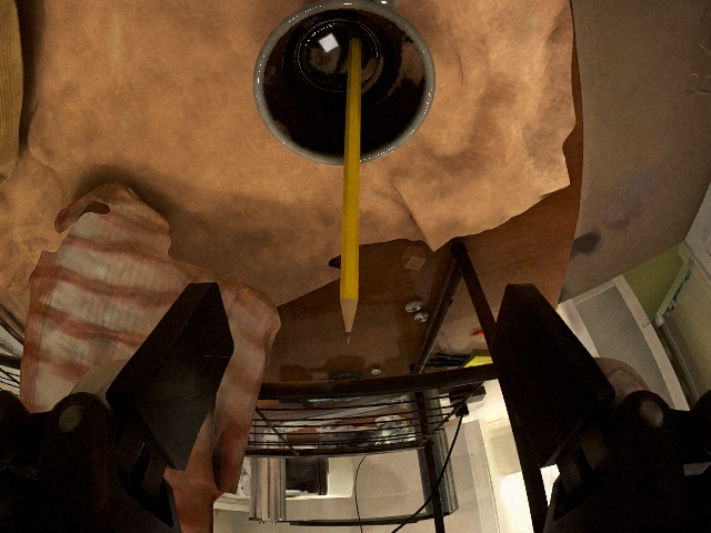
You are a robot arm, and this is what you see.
1. offset fingertips→the shoe rack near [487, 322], gripper frame, all three axes
(A) left by 4.3 in, up by 4.4 in, forward by 5.3 in (B) right by 4.3 in, down by 4.4 in, forward by 5.3 in (C) left by 4.3 in, down by 4.4 in, forward by 5.3 in (D) right by 4.3 in, up by 4.4 in, forward by 5.3 in
B
2. How distant is the yellow pencil near [352, 119] from the gripper fingertips?
(A) 3.8 in (B) 2.3 in
A
3. Is pixel [517, 81] positioned less than 10 in from the arm's fingertips?
(A) No (B) Yes
B
4. alignment move for pixel [380, 314]?
(A) right by 1.2 in, up by 7.5 in (B) left by 1.2 in, up by 7.5 in (C) left by 1.2 in, down by 7.5 in (D) right by 1.2 in, down by 7.5 in
D
5. how far is the hand from pixel [479, 287] at the finger tips
(A) 4.1 in (B) 8.9 in
B
6. tcp to pixel [380, 314] along the approach axis, how far
(A) 10.3 in (B) 31.3 in (C) 17.9 in
A
